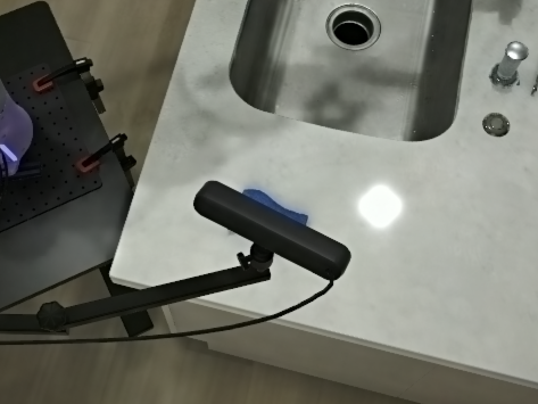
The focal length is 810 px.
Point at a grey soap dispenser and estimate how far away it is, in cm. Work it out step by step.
Position in the image: (505, 67)
Opposite edges: (500, 72), (523, 43)
Size in pixels = sqrt((523 - 500)**2 + (72 - 43)**2) = 37 px
True size ~ 6.7 cm
Distance from the camera = focal length * true size / size in pixels = 810 * 6.7 / 37 = 146.7 cm
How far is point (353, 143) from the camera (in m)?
1.39
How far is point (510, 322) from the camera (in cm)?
125.5
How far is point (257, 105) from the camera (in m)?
1.69
